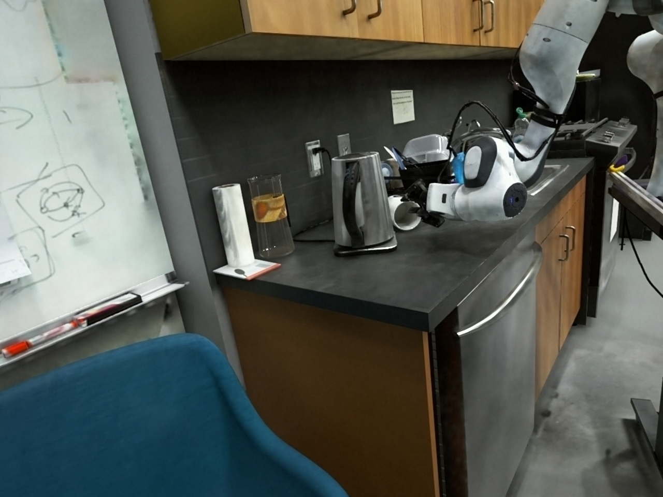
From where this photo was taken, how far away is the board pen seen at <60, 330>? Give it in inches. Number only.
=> 37.3
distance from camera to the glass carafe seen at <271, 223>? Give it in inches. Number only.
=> 44.4
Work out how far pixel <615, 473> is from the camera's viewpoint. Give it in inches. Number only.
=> 54.3
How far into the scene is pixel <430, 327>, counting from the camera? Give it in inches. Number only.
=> 29.9
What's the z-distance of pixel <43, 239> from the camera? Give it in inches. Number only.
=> 37.3
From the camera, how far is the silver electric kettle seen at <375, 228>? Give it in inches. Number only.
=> 42.0
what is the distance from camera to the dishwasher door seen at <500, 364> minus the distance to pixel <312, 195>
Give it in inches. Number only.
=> -12.4
